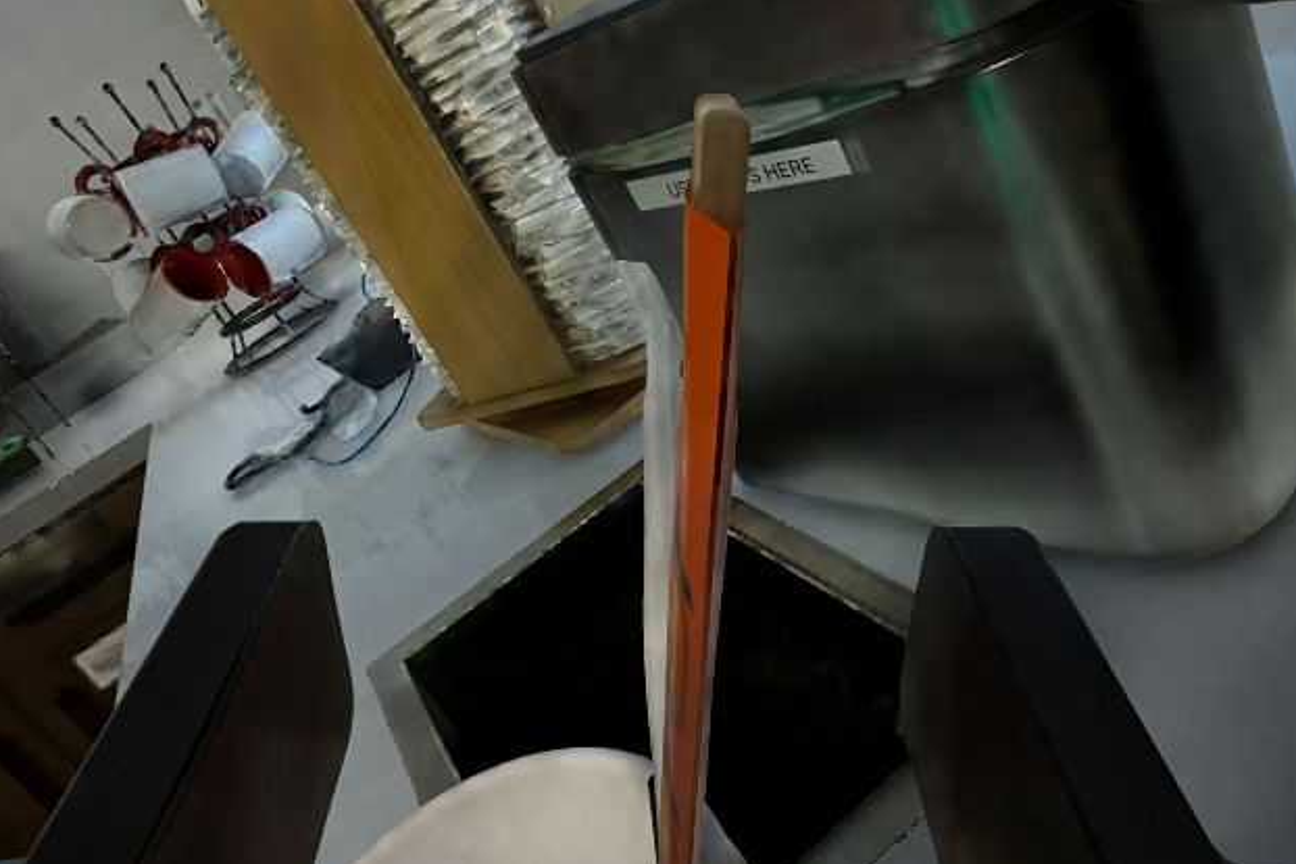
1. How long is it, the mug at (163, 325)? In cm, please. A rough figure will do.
The length of the mug at (163, 325) is about 14 centimeters.
